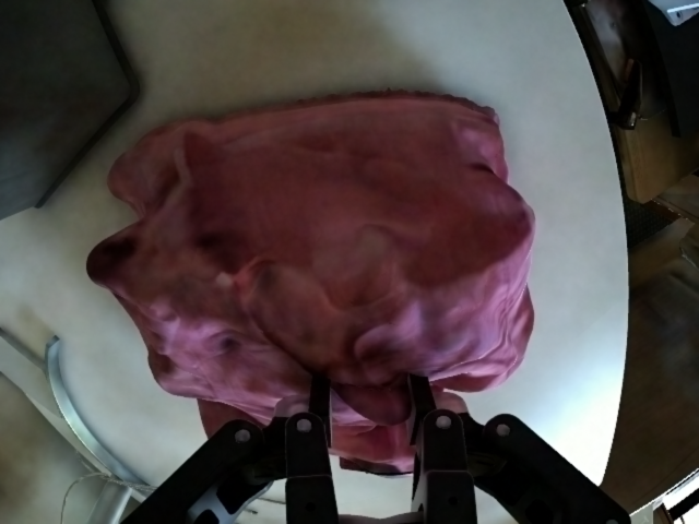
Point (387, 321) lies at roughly 0.092 m from the camera.
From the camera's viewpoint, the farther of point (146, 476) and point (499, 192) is point (146, 476).
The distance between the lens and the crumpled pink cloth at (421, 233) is 0.110 m.
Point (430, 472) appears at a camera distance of 0.072 m.
